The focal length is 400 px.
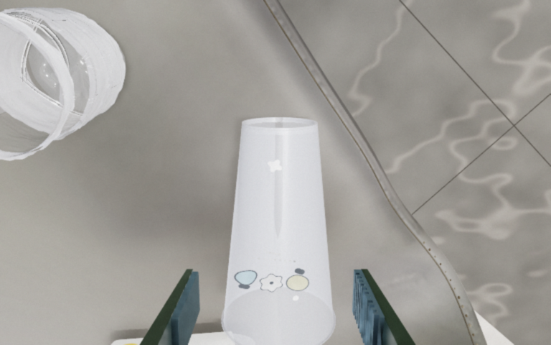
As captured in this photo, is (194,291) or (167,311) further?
(194,291)

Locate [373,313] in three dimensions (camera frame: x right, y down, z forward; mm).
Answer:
(41, 59, 169)

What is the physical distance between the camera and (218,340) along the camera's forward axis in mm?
326

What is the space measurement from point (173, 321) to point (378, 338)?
0.09 m

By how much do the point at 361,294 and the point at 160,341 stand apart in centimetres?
9.4

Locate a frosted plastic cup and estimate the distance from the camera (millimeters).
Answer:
(265, 298), 255 millimeters

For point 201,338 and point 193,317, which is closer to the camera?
point 193,317

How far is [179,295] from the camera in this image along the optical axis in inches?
7.23

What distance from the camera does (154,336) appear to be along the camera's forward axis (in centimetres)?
15.3

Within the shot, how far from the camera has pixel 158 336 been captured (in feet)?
0.50

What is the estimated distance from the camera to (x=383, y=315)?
168 millimetres

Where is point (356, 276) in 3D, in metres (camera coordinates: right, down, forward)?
(0.041, 0.053, 0.205)

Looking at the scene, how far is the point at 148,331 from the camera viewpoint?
0.16m

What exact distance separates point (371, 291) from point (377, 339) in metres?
0.02

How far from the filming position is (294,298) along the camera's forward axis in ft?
0.84

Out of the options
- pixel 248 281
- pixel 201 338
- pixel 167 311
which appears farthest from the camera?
pixel 201 338

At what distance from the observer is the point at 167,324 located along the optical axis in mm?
162
